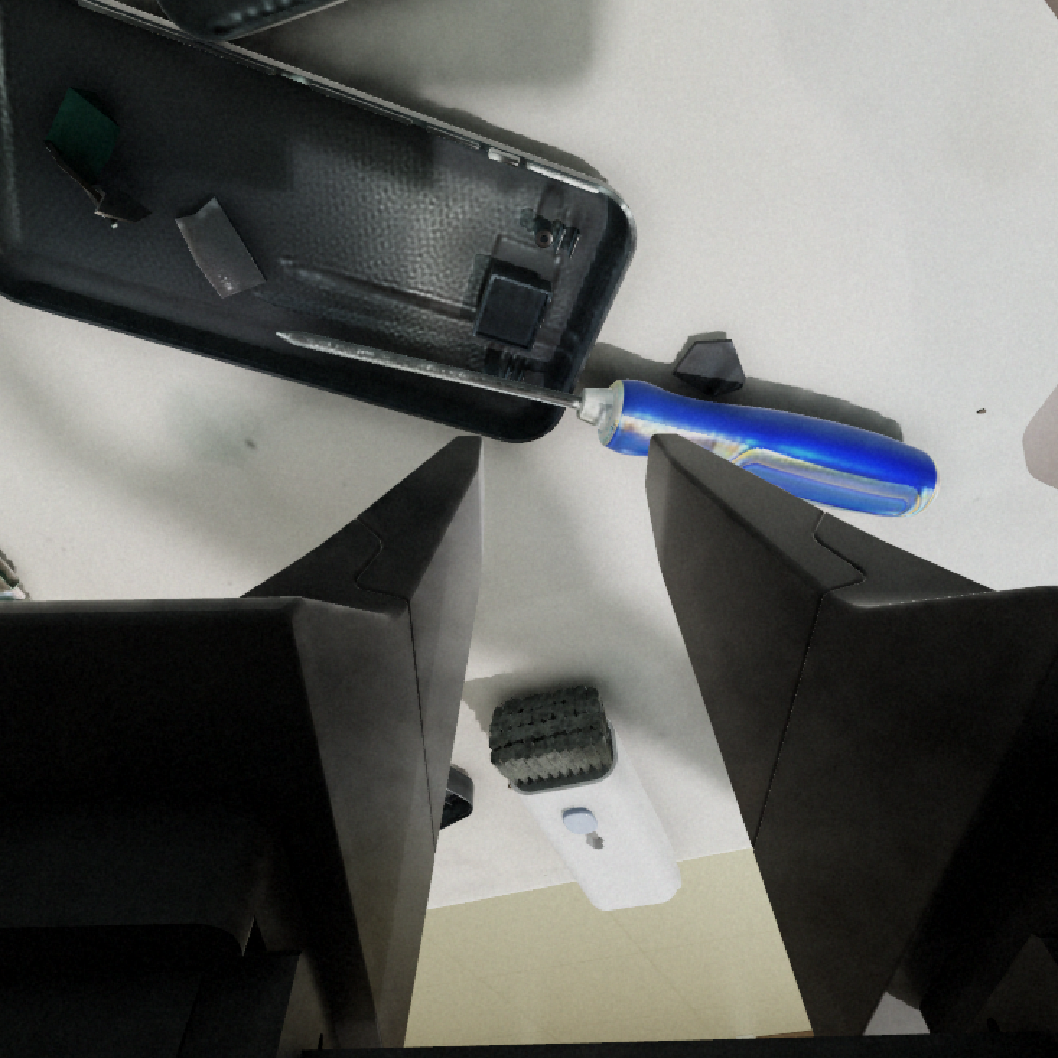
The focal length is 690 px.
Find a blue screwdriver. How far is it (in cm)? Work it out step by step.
Pixel: (866, 462)
Opposite edges: (293, 330), (939, 492)
Apparent size = sqrt((939 - 293)^2 + (492 - 330)^2) = 666 px
Actual size ≈ 16.6 cm
Depth = focal length * actual size / apparent size = 690 * 16.6 / 666 = 17.2 cm
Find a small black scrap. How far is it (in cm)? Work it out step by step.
Pixel: (706, 373)
Opposite edges: (678, 378), (738, 358)
Apparent size = sqrt((738 - 678)^2 + (378 - 358)^2) = 63 px
Actual size ≈ 1.6 cm
Depth = focal length * actual size / apparent size = 690 * 1.6 / 63 = 17.5 cm
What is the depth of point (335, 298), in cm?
16.7
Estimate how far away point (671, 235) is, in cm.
16.0
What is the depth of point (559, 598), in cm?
23.1
